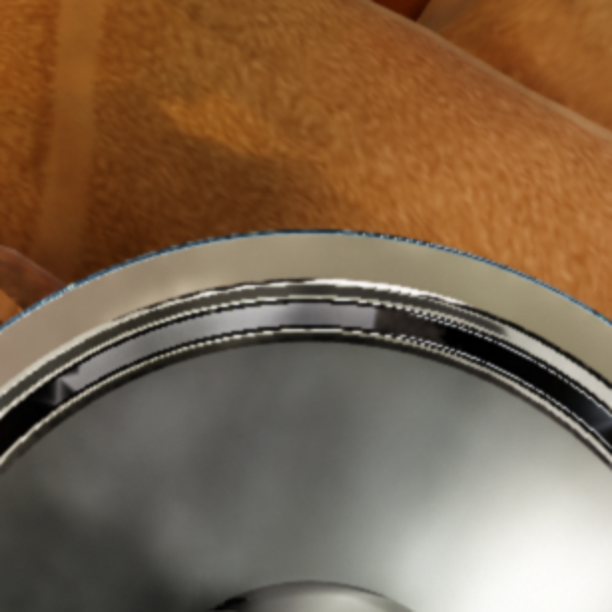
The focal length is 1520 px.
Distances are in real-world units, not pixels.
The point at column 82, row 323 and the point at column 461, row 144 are 0.130 meters apart.
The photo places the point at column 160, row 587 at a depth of 0.141 meters.
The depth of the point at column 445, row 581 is 0.141 meters.
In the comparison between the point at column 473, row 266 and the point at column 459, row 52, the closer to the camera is the point at column 473, row 266.
